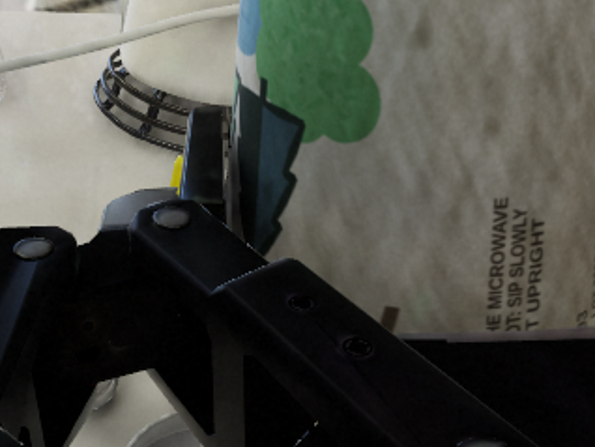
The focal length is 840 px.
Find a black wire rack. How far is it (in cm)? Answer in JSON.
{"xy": [111, 94], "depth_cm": 69.4}
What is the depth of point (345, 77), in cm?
11.7
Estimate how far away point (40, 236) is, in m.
0.115
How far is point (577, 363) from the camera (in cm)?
9.5
